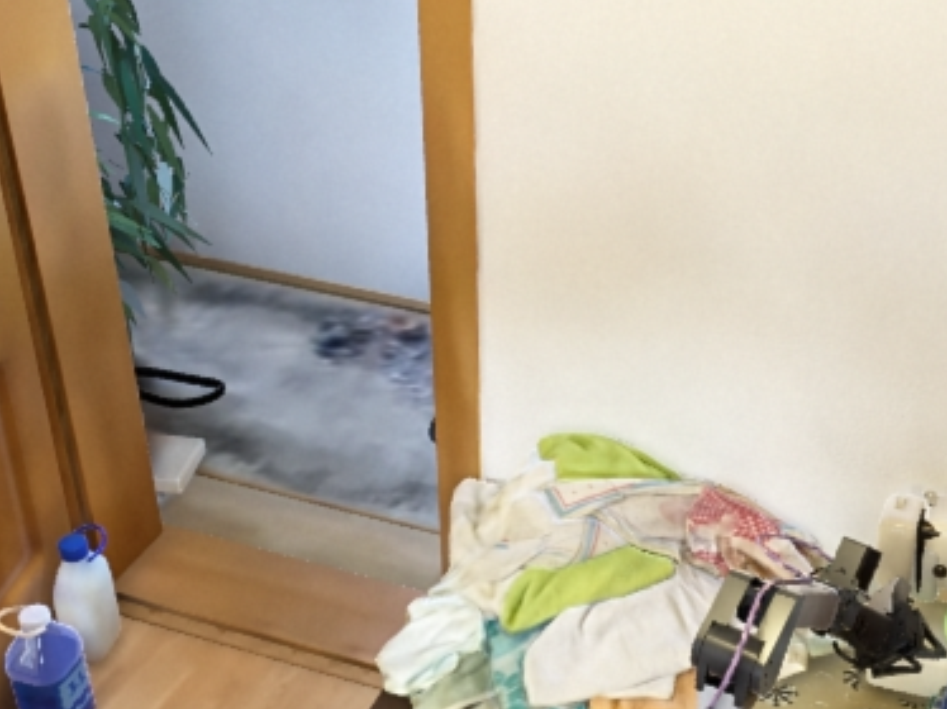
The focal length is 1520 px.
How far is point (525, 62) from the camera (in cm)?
210.2
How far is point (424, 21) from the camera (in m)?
2.100
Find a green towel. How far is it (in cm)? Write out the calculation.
Location: (527, 608)
Edge pixels: (501, 608), (656, 554)
Apparent span = sqrt((656 - 501)^2 + (608 - 554)^2) = 164 px
True span: about 25.3 cm
Distance from the camera = focal length * true span / apparent span = 1520 * 25.3 / 164 = 234.5 cm
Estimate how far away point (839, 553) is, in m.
2.016
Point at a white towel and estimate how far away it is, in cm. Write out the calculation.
Location: (646, 652)
Edge pixels: (611, 600), (650, 698)
Apparent span = sqrt((650 - 611)^2 + (698 - 600)^2) = 105 px
True span: about 15.2 cm
Distance from the camera = focal length * true span / apparent span = 1520 * 15.2 / 105 = 220.0 cm
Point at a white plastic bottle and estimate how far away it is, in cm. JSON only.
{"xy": [82, 568], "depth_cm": 285.6}
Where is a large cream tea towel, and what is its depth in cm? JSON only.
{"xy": [507, 515], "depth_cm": 230.3}
